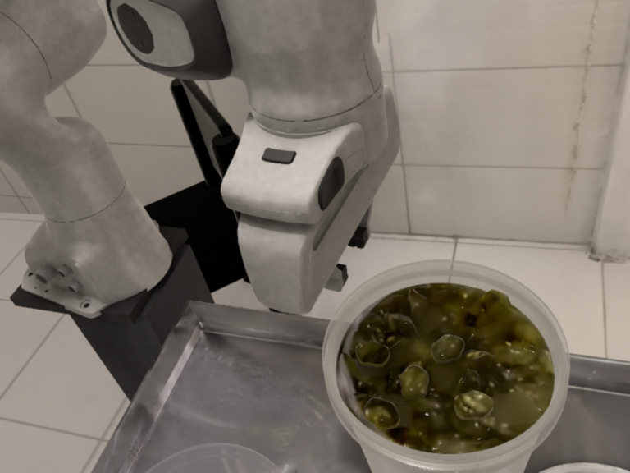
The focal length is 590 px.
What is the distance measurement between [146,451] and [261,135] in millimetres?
436

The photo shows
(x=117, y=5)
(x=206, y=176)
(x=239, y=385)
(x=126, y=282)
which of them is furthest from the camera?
(x=206, y=176)

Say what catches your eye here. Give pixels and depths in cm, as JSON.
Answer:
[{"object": "pickle slice", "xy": [416, 383], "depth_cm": 47.5}]

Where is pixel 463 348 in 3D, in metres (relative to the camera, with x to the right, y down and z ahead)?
(0.125, 0.094, 0.496)

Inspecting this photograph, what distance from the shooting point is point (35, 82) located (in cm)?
60.9

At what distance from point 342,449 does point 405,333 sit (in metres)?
0.17

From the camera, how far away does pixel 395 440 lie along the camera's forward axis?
45.2 cm

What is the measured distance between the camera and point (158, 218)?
180.1 cm

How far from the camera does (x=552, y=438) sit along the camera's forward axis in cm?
58.5

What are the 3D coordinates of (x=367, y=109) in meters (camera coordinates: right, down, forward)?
(0.032, -0.077, 0.359)

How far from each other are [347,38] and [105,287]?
57.5 centimetres

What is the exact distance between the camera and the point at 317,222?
0.36 meters

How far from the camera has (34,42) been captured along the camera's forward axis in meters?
0.60

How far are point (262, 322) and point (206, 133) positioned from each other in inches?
39.54

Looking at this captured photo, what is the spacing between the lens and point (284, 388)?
2.220ft

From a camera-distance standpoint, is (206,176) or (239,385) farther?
(206,176)

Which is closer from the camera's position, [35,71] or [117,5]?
[117,5]

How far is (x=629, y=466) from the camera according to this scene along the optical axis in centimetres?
55.3
